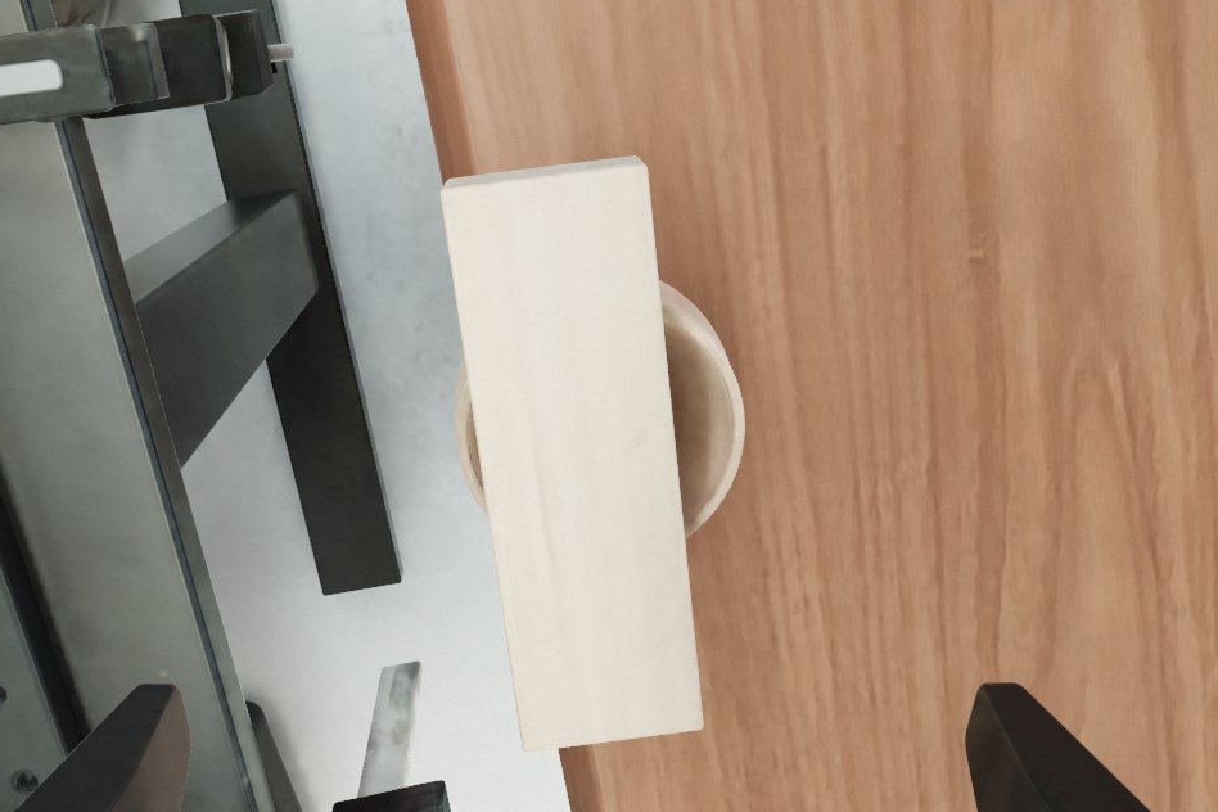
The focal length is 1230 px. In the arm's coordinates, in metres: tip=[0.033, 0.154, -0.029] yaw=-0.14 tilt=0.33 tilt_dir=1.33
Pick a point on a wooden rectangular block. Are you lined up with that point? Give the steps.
Wooden rectangular block: at (538, 321)
Going straight down, the gripper lands at: (562, 540)
Error right in the image ≈ -0.003 m
Error up in the image ≈ 0.034 m
Image right, in the arm's axes = (cos(yaw), sin(yaw)) = (cos(-0.14), sin(-0.14)) = (0.990, -0.140)
Image up, in the arm's axes = (-sin(yaw), cos(yaw)) = (0.140, 0.990)
Move = error right × image right + error up × image up = -0.003 × (0.990, -0.140) + 0.034 × (0.140, 0.990) = (0.002, 0.034) m
Goal = tip + move = (0.033, 0.154) + (0.002, 0.034) = (0.035, 0.188) m
Length of the move = √(0.002² + 0.034²) = 0.034 m
Lined up (within 0.02 m)? 0.034 ≥ 0.02, so no
